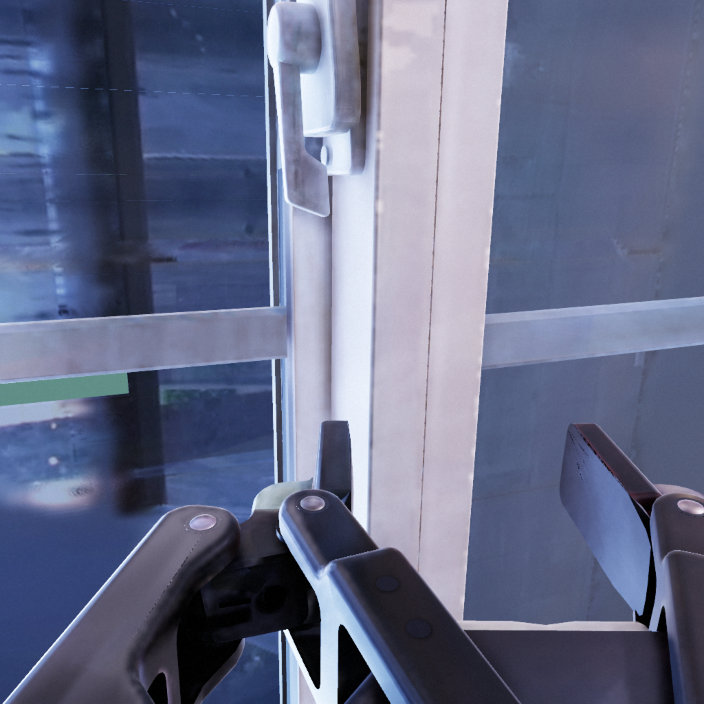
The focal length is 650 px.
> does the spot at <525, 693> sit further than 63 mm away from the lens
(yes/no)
Yes.
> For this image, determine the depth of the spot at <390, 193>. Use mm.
152 mm.
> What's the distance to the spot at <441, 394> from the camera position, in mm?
173 mm.
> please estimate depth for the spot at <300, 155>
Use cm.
15.6 cm.
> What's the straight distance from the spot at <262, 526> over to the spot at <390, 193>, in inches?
3.2 in.
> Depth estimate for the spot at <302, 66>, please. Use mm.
153 mm.
